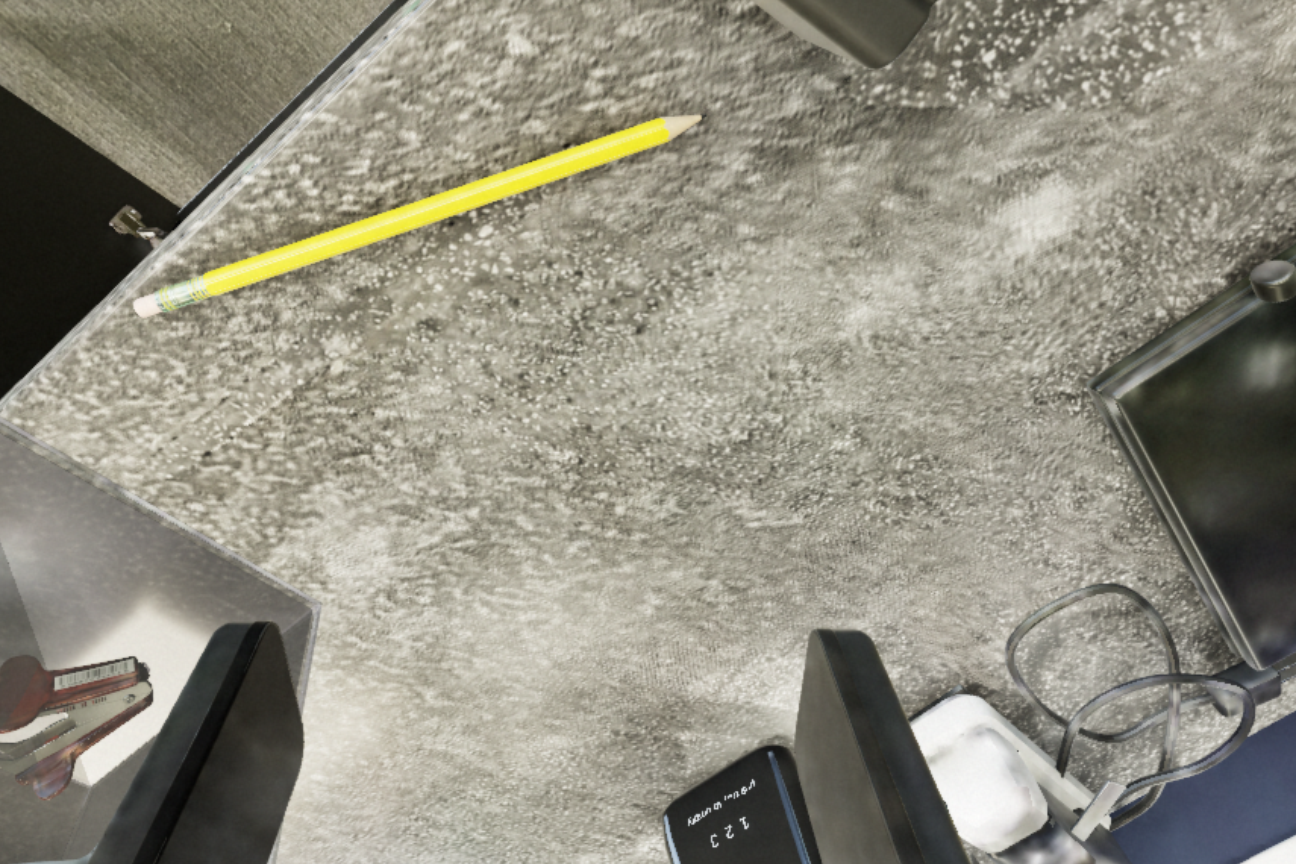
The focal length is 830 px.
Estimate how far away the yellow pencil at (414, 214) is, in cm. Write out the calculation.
Actual span ≈ 18.8 cm
Endpoints: (135, 310), (706, 115)
Span in the image = √((706 − 135)² + (310 − 115)²) = 603 px
Distance = focal length × actual span ÷ span in the image = 830 × 18.8 ÷ 603 = 25.9 cm
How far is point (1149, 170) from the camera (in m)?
0.30
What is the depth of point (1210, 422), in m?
0.34
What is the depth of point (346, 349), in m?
0.28
